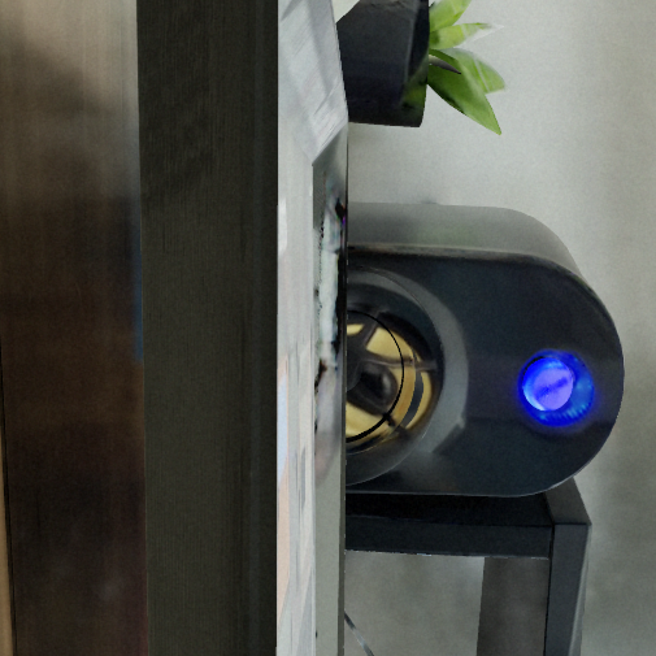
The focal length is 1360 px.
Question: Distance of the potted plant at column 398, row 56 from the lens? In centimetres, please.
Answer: The potted plant at column 398, row 56 is at a depth of 67.0 cm.

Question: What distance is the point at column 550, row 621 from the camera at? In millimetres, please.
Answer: The distance between the lens and the point at column 550, row 621 is 644 mm.

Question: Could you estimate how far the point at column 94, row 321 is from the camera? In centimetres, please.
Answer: Looking through the camera, the point at column 94, row 321 is about 26.6 cm away.

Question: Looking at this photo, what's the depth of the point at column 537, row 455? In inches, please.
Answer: Along the camera's viewing axis, the point at column 537, row 455 is 24.3 in out.

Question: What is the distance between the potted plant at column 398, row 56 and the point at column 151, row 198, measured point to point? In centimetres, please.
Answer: From the potted plant at column 398, row 56 to the point at column 151, row 198 it is 57.3 cm.

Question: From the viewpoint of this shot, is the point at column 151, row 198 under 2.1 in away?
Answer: No

